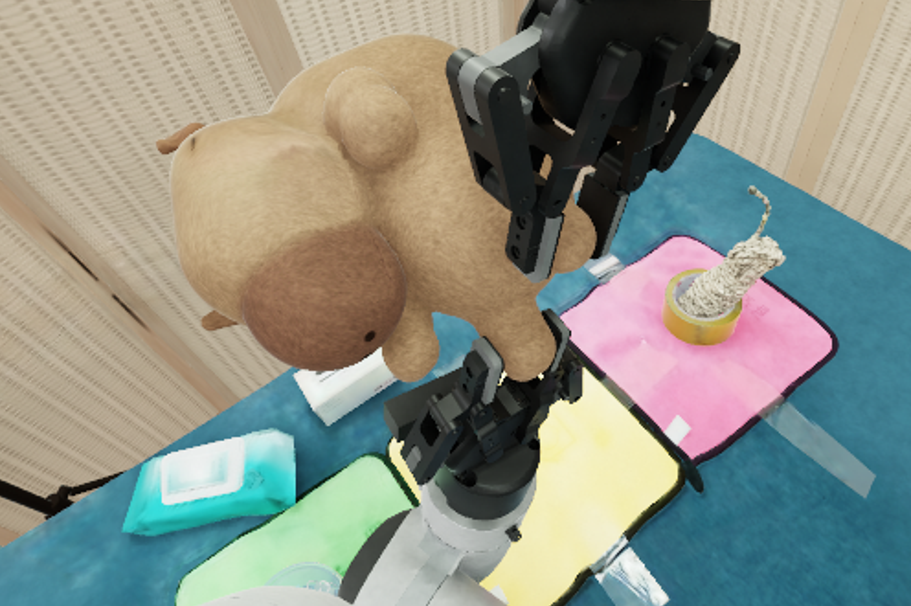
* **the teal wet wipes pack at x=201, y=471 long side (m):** 0.21
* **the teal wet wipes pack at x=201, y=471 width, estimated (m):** 0.10
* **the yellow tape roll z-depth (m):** 0.78
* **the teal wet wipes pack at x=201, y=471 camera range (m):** 0.73
